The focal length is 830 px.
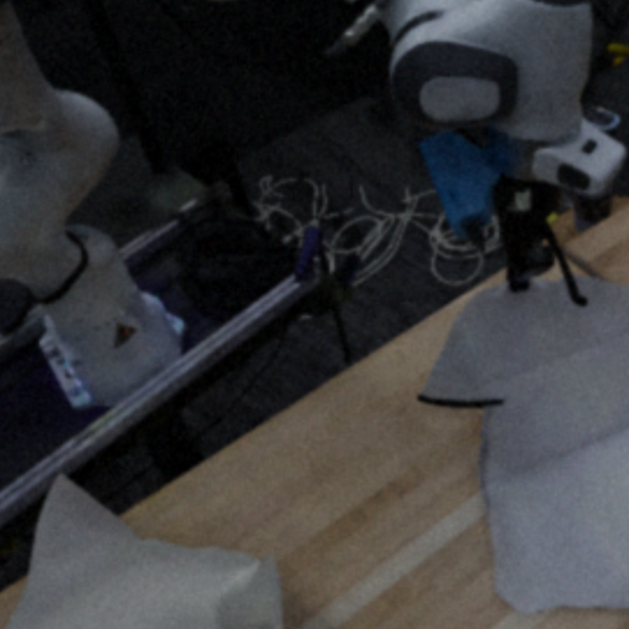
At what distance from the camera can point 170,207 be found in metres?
1.410

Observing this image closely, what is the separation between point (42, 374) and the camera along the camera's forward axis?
121.6 cm

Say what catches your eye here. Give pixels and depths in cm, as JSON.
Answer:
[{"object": "white cloth", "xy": [567, 528], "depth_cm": 91.6}]

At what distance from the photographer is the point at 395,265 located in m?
2.629

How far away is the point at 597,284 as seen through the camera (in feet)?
3.103

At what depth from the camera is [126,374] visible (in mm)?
1120

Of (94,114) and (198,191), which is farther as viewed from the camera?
(198,191)

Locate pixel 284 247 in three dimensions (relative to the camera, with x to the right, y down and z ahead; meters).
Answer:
(-0.043, -0.104, 1.271)

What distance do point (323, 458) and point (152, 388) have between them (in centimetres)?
25.6

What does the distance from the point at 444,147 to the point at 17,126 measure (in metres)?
0.419

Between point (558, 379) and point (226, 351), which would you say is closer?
point (558, 379)

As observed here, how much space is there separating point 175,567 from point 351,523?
0.223 metres

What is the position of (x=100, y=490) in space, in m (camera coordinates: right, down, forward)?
(-0.565, 0.471, 2.304)

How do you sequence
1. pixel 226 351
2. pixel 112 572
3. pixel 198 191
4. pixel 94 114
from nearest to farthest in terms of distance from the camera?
pixel 112 572, pixel 94 114, pixel 226 351, pixel 198 191

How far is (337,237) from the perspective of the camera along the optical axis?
2.763 meters

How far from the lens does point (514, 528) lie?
93.0 centimetres

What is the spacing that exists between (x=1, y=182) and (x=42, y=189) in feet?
0.135

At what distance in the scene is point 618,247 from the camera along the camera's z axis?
117.9 centimetres
